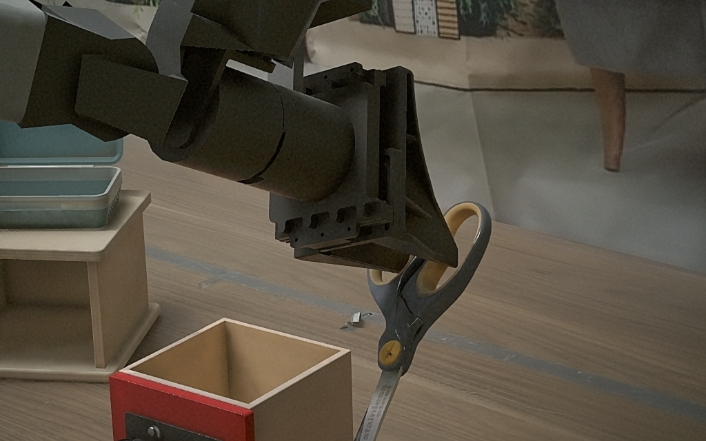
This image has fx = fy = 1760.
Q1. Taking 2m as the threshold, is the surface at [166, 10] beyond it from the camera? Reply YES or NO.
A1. NO

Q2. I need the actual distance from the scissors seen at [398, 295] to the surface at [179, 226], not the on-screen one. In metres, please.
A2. 0.74m

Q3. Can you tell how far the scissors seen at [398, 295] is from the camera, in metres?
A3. 1.03m

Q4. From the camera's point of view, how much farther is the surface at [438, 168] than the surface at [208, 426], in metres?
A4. 0.62m

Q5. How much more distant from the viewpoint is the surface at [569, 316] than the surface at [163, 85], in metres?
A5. 0.62m

